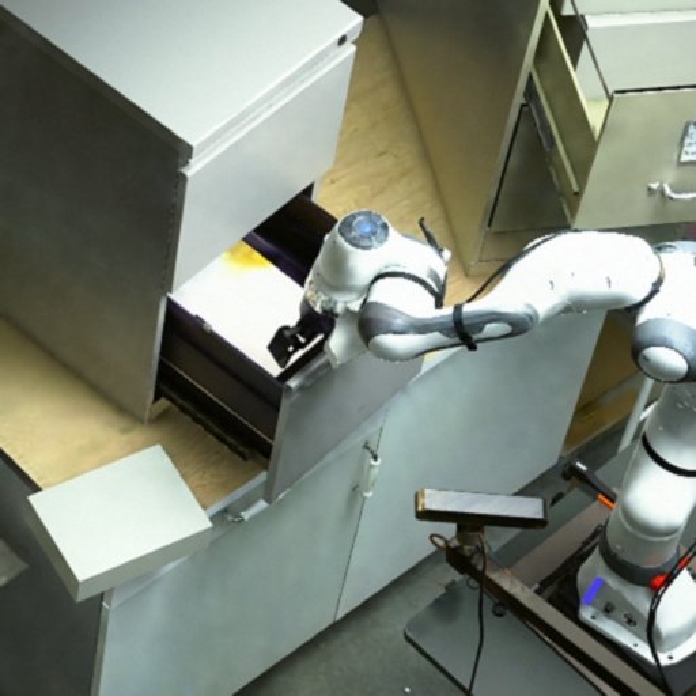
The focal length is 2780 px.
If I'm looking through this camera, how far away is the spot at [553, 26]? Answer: About 4.25 m.
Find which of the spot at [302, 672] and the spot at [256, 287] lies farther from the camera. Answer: The spot at [302, 672] is further away.
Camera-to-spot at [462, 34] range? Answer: The camera is 4.62 m from the spot at [462, 34].
